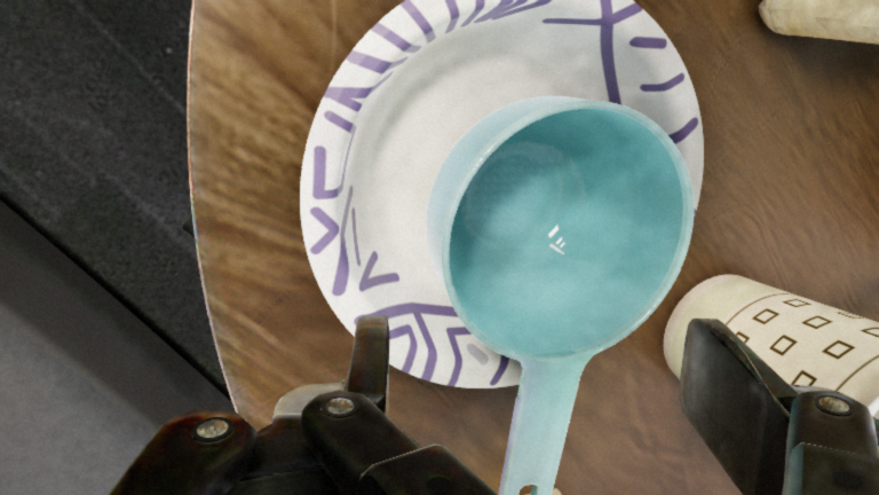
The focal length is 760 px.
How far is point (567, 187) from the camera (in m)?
0.299
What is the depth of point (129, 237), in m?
1.309
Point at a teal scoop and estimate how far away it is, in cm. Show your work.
Pixel: (573, 242)
Edges: (425, 220), (626, 336)
Size in pixels = √((626 - 425)² + (336 - 220)²) = 232 px
Real size ≈ 8.4 cm
Depth = focal length × real size / size in pixels = 760 × 8.4 / 232 = 27.5 cm
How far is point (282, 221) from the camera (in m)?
0.276
